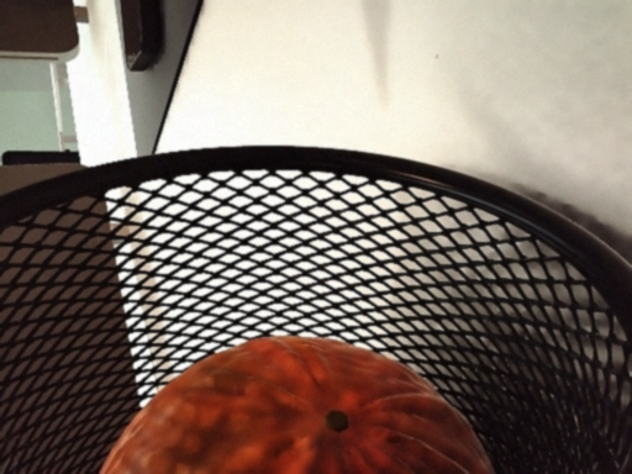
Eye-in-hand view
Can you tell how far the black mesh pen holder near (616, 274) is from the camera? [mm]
64

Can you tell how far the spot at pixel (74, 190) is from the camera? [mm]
89

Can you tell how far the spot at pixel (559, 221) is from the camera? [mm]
76

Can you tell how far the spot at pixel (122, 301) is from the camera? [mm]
102

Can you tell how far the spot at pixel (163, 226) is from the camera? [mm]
102

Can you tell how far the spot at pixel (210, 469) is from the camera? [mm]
71

